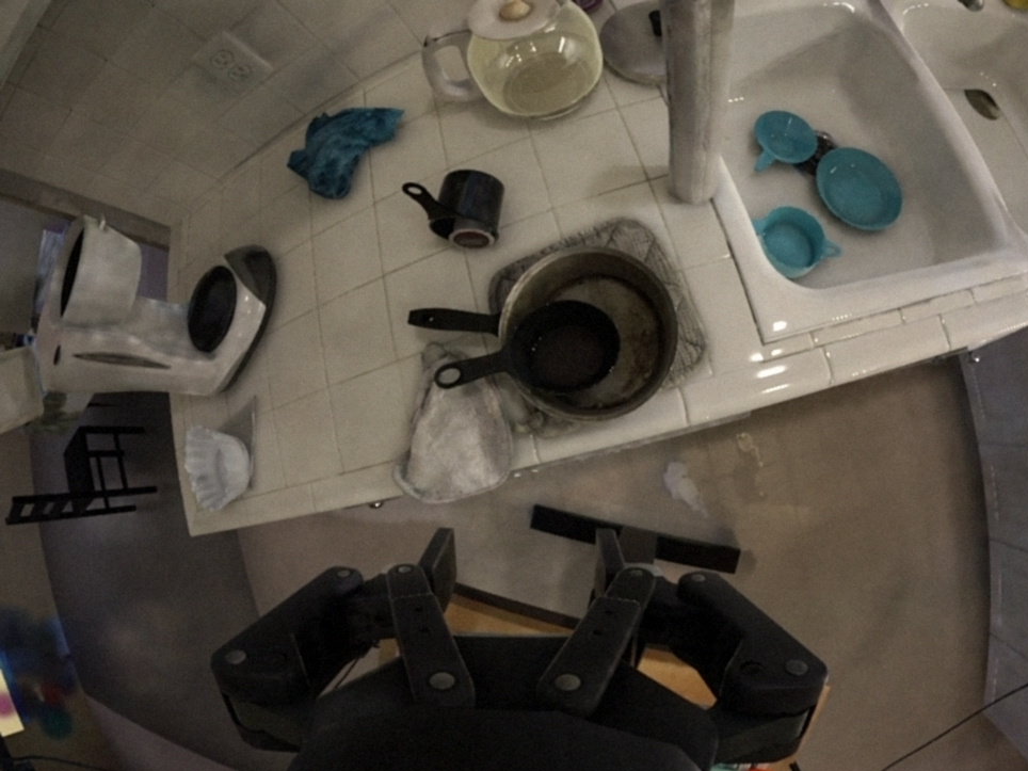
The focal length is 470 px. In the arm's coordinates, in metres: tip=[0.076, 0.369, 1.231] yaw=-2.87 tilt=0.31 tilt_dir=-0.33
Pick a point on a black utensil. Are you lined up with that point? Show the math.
Black utensil: pixel (562, 342)
Where the gripper would land: (649, 443)
Gap right in the image ~ -0.048 m
Gap up in the image ~ 0.132 m
Image right, in the arm's axes = (cos(yaw), sin(yaw)) = (cos(-2.87), sin(-2.87)) = (-0.963, -0.268)
Image up, in the arm's axes = (-sin(yaw), cos(yaw)) = (0.268, -0.963)
Move = gap right * image right + gap up * image up = -0.048 * (-0.963, -0.268) + 0.132 * (0.268, -0.963) = (0.082, -0.114) m
Goal = tip + move = (0.076, 0.369) + (0.082, -0.114) = (0.158, 0.255) m
Distance to move = sqrt(0.082**2 + (-0.114)**2) = 0.140 m
Lined up (within 0.02 m)? 0.140 >= 0.02, so no
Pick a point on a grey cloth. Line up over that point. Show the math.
Grey cloth: pixel (444, 439)
Where the gripper would land: (649, 443)
Gap right in the image ~ -0.175 m
Gap up in the image ~ 0.034 m
Image right, in the arm's axes = (cos(yaw), sin(yaw)) = (cos(-2.87), sin(-2.87)) = (-0.963, -0.268)
Image up, in the arm's axes = (-sin(yaw), cos(yaw)) = (0.268, -0.963)
Move = gap right * image right + gap up * image up = -0.175 * (-0.963, -0.268) + 0.034 * (0.268, -0.963) = (0.178, 0.014) m
Goal = tip + move = (0.076, 0.369) + (0.178, 0.014) = (0.254, 0.383) m
Distance to move = sqrt(0.178**2 + 0.014**2) = 0.179 m
Lined up already (within 0.02 m)? 0.179 >= 0.02, so no
